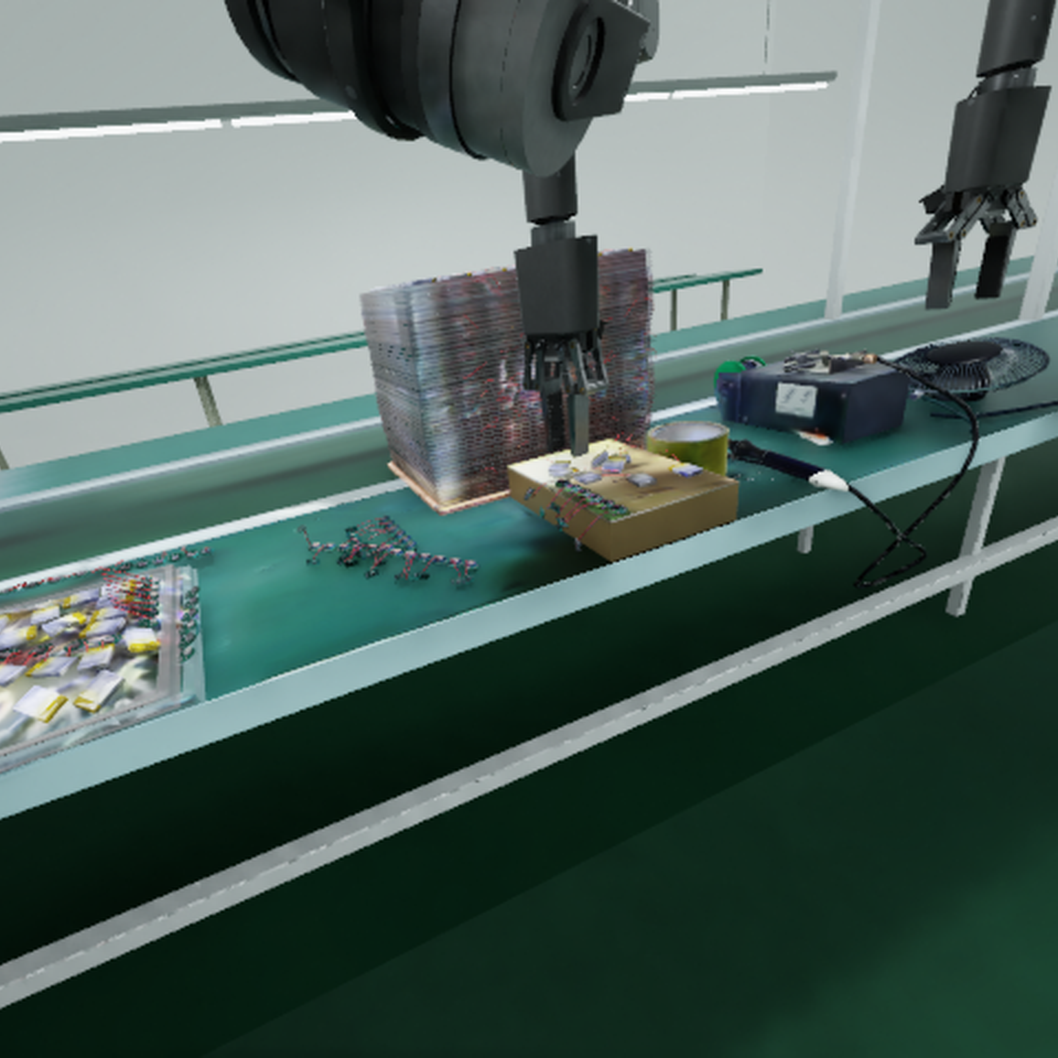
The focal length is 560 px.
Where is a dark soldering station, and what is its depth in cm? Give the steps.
Location: (867, 402)
Endpoints: (841, 444), (844, 354)
Size in the image = √((844 - 841)² + (444 - 354)²) = 90 px
Actual size ≈ 11.6 cm
Depth = focal length · actual size / size in the image = 560 · 11.6 / 90 = 72.2 cm
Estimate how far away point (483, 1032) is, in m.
0.812
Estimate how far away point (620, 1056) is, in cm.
76.6
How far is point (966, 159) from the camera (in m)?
0.551
